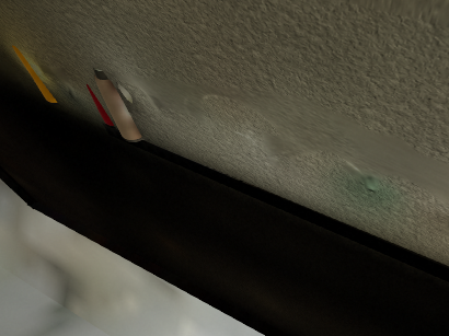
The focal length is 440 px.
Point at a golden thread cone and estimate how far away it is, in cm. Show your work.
Position in the image: (45, 89)
Opposite edges: (12, 46), (54, 105)
Apparent size = √((54 - 12)² + (105 - 46)²) = 72 px
Real size ≈ 10.9 cm
Depth = focal length · real size / apparent size = 440 · 10.9 / 72 = 66.6 cm
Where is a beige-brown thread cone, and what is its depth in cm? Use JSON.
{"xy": [106, 91], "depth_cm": 56.2}
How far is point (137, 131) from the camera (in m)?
0.630
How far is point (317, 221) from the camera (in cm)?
57.1
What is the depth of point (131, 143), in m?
0.681
